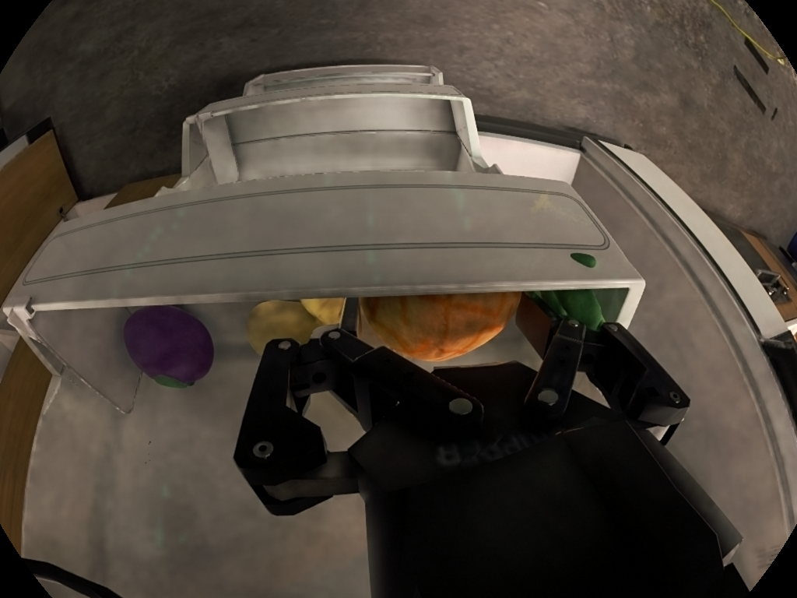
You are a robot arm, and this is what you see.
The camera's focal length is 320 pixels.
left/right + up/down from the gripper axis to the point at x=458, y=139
0.102 metres right / 0.111 metres up
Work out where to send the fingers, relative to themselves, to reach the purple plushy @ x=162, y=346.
0.194 metres left / 0.036 metres down / 0.006 metres forward
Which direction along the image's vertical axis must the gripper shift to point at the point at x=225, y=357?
Down
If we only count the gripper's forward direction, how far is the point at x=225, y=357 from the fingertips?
Approx. 0.076 metres
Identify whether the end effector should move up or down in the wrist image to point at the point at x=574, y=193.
Up
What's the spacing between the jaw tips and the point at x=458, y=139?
Approx. 0.396 metres
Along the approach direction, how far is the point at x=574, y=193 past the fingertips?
Approx. 0.010 metres
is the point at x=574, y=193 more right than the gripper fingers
Yes
